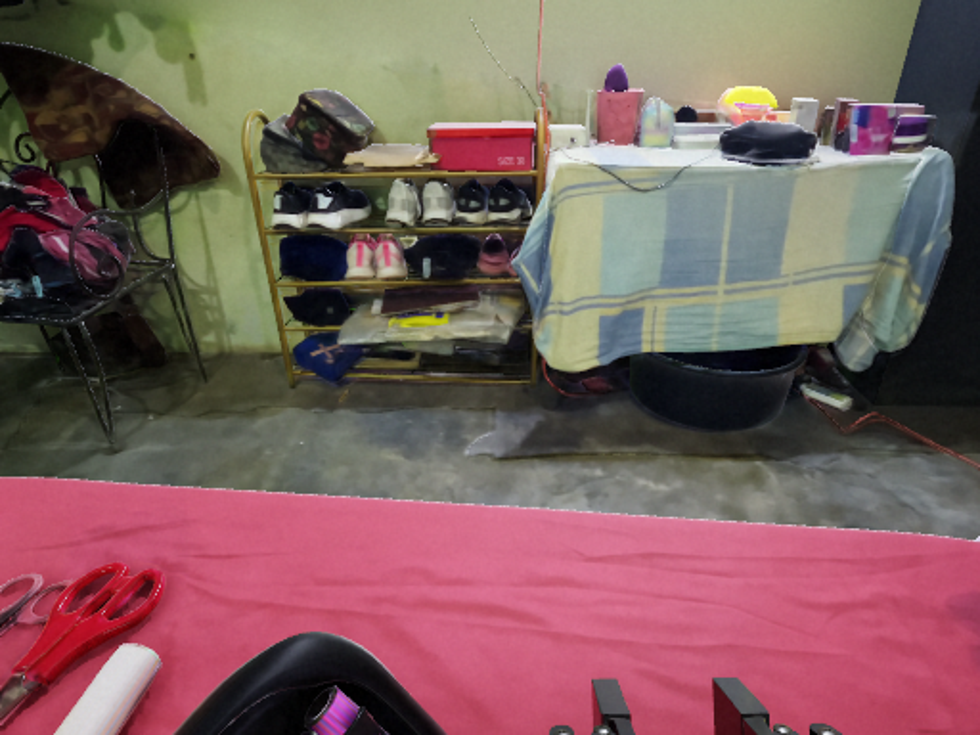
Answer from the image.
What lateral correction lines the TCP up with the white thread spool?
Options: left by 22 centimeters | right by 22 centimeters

left by 22 centimeters

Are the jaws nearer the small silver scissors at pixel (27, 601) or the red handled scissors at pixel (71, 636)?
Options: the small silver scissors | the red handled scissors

the red handled scissors

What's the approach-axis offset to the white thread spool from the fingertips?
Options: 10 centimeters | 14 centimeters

10 centimeters

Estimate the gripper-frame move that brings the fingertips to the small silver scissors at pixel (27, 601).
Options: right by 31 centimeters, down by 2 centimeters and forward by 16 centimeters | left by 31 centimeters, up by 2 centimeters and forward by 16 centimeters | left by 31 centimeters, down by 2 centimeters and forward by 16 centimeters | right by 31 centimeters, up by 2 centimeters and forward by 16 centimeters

left by 31 centimeters, down by 2 centimeters and forward by 16 centimeters

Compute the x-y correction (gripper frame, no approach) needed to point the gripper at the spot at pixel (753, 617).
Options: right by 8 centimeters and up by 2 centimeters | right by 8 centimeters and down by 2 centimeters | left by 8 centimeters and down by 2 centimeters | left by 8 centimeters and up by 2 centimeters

right by 8 centimeters and down by 2 centimeters

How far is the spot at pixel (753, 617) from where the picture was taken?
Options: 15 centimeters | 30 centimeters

30 centimeters

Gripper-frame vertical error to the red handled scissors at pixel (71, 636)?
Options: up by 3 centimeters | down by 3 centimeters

down by 3 centimeters

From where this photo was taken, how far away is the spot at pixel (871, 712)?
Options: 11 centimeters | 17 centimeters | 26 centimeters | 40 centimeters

26 centimeters

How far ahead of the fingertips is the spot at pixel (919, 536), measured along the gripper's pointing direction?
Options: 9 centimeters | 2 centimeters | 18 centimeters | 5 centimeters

18 centimeters

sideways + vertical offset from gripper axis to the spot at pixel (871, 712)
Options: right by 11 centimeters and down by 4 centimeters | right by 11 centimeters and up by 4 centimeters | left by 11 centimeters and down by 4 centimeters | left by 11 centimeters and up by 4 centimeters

right by 11 centimeters and down by 4 centimeters

